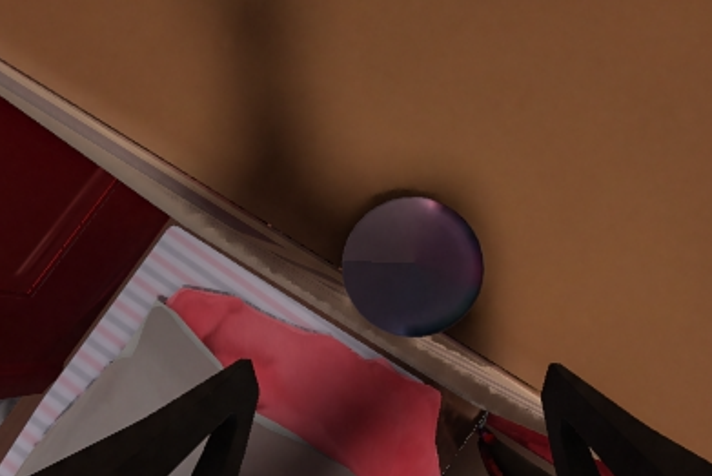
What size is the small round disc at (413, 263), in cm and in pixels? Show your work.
Real size: about 5.4 cm
Edges: (413, 196), (413, 337)
Size in the image = 337 - 196 = 141 px
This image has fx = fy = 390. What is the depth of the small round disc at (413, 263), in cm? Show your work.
Distance = focal length * real size / size in the image = 390 * 5.4 / 141 = 14.9 cm
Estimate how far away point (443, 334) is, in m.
0.156
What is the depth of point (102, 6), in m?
0.175
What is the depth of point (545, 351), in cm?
15.5
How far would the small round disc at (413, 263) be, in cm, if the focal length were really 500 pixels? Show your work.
Distance = focal length * real size / size in the image = 500 * 5.4 / 141 = 19.1 cm
